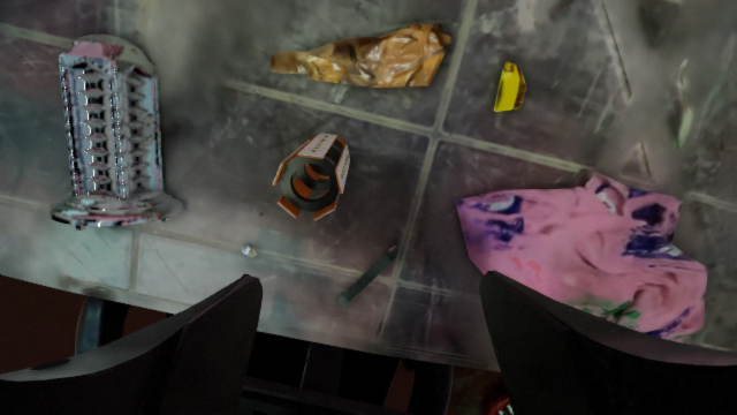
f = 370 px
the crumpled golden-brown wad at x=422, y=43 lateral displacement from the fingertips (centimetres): right: 4.3
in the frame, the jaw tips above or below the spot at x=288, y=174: below
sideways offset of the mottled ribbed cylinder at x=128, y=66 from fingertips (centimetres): left: 17.1
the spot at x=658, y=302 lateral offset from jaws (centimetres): right: 24.3
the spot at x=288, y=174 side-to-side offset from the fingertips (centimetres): left: 4.6
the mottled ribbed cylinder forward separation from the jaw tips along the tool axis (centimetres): 18.5
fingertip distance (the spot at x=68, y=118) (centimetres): 26.7
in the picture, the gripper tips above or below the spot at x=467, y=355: above
